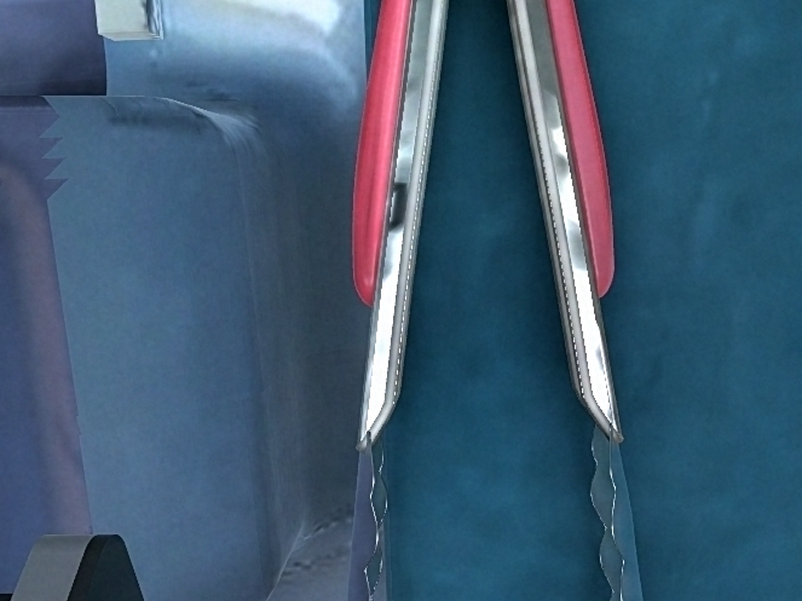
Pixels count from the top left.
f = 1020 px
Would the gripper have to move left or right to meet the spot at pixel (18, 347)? left
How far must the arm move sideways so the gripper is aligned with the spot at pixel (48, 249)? 175 mm left
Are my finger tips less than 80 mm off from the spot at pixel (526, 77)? no
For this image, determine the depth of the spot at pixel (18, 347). 394 mm
